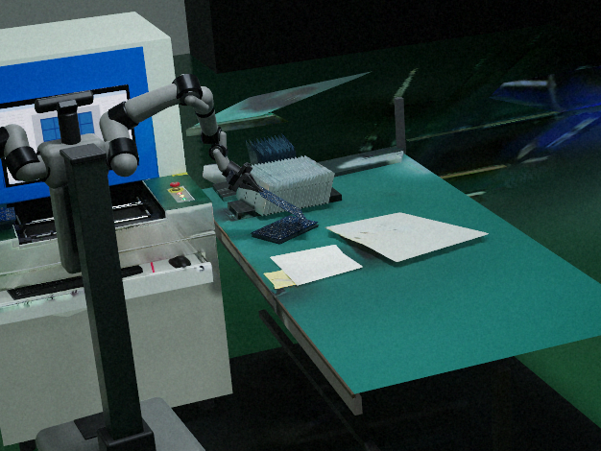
1. Identify whichever of the spot at [64, 243] and the spot at [142, 196] lies farther from the camera.
the spot at [142, 196]
2. For this image, determine the depth of the spot at [108, 241].
3.61 m
3. The blue circuit board panel @ [274, 198] — depth?
4.06 m
4. Check whether the distance from the camera to the white sheet @ [402, 243] exceeds 2 m. Return a boolean.
true
5. Please report the distance between the lens and the spot at [73, 242].
3.69 m
6. Can you estimate how far the blue circuit board panel @ [274, 198] is from the white sheet @ [402, 243]?
0.48 m
7. Given 3 m, is the spot at [88, 435] nearer the camera than that? Return a boolean.
false
